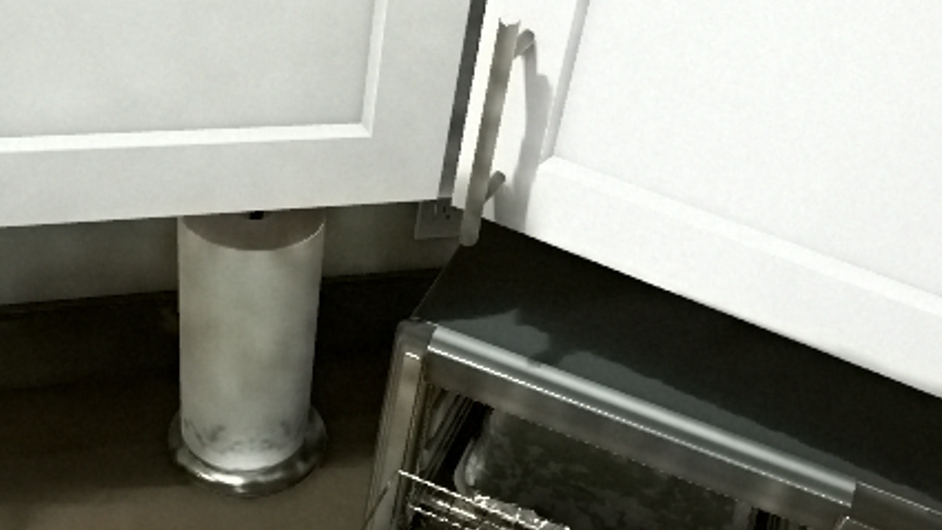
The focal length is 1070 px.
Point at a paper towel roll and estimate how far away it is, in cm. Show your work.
Position in the image: (251, 280)
Edge pixels: (179, 341), (314, 341)
Apparent span = 314 - 179 = 135 px
Actual span ≈ 12.7 cm
Distance from the camera = focal length × actual span / apparent span = 1070 × 12.7 / 135 = 100.7 cm
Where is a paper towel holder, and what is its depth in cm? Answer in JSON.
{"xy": [302, 460], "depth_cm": 110.9}
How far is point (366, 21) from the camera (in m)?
0.658
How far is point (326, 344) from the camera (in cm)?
125.3
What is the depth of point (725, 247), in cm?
66.6
